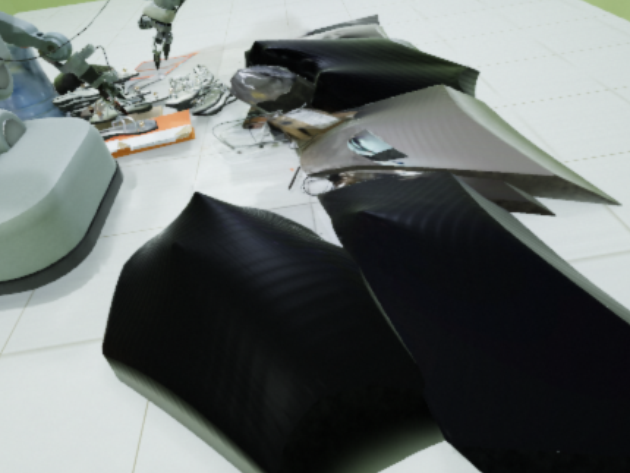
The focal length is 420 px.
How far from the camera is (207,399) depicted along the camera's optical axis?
2.548ft

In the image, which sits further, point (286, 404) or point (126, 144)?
point (126, 144)

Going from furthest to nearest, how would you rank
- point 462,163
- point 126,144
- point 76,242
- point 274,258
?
1. point 126,144
2. point 462,163
3. point 76,242
4. point 274,258

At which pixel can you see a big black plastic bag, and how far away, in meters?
(337, 84), 1.641 meters

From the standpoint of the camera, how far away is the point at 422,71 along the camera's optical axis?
173.5cm

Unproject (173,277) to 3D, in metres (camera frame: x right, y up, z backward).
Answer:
(-0.318, -0.093, -0.945)

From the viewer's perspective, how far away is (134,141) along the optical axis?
5.229 ft

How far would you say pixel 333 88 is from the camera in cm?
164.3

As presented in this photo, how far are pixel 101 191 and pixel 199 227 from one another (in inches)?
17.65

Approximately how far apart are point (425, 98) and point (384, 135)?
0.292 m

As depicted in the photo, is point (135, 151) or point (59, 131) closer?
point (59, 131)

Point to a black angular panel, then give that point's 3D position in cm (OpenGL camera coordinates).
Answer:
[220,298], at (-20.1, -13.2, -88.8)

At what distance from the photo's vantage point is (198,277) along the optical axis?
925mm

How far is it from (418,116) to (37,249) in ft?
3.824

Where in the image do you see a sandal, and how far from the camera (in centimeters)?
(68, 97), 187.8 centimeters

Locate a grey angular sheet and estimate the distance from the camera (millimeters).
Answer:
(446, 144), 1264 millimeters

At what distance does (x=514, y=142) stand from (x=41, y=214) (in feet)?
4.336

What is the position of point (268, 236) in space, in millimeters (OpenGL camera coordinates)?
(-113, -1, -1029)

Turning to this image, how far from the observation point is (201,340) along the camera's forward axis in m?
0.845

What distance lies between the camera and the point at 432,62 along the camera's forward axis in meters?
1.813

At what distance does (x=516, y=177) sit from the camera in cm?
115.5
